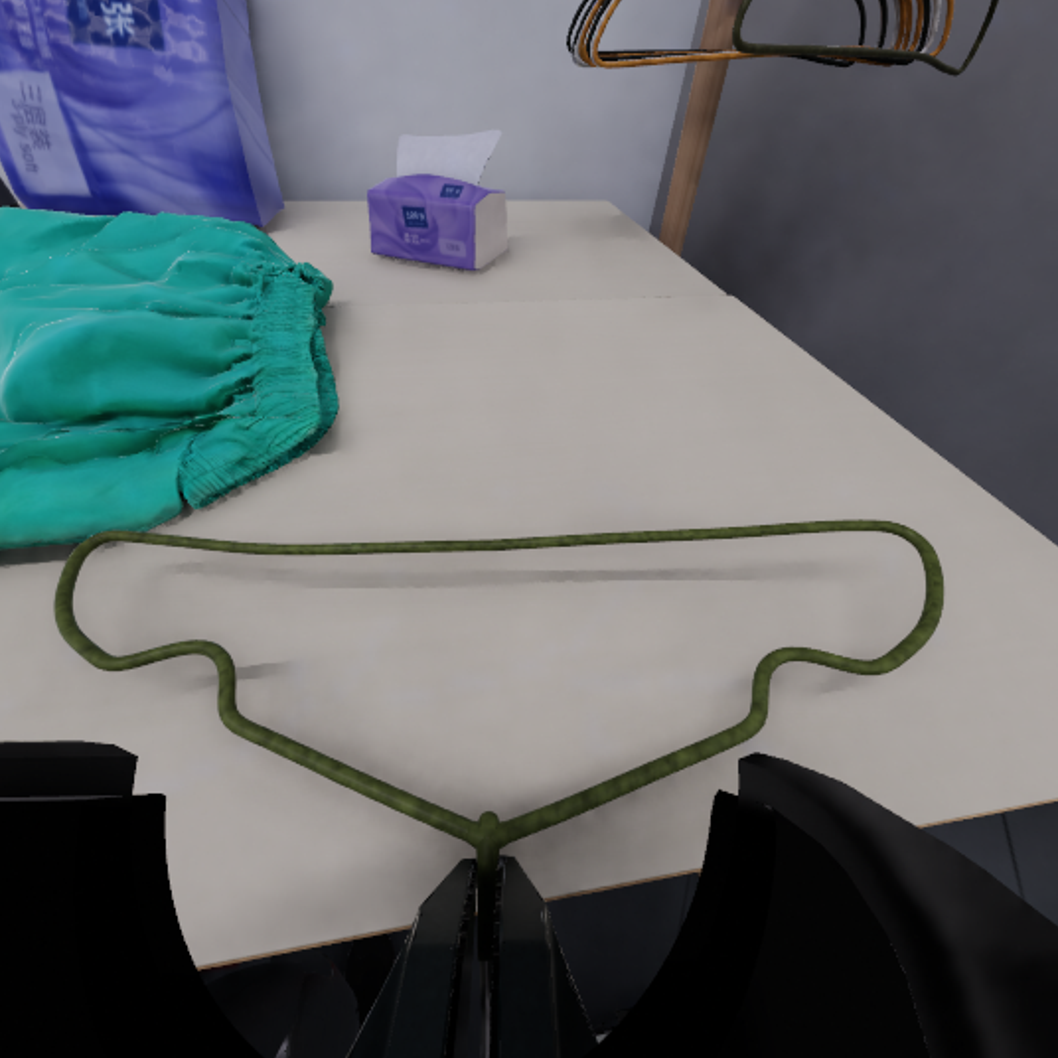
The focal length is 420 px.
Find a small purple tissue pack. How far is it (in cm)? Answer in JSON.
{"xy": [468, 226], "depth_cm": 39.7}
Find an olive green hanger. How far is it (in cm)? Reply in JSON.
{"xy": [478, 831], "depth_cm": 9.2}
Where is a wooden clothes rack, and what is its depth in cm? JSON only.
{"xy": [681, 178], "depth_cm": 50.4}
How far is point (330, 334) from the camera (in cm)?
32.7
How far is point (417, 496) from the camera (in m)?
0.21
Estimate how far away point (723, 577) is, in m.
0.18
